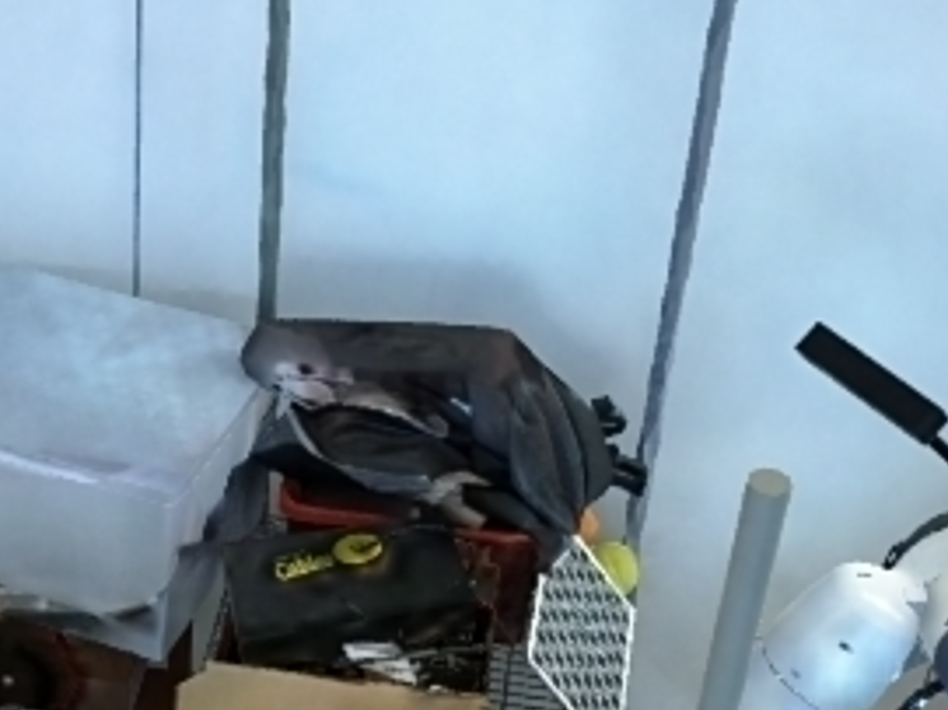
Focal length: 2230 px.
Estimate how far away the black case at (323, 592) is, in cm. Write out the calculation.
Actual span ~ 26.8 cm
Endpoints: (231, 608), (464, 569)
Span in the image = sqrt((464 - 231)**2 + (608 - 569)**2) = 236 px
Distance from the camera = focal length * actual span / span in the image = 2230 * 26.8 / 236 = 253.2 cm
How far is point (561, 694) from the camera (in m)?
2.62
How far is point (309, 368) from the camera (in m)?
2.64
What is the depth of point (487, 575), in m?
2.66
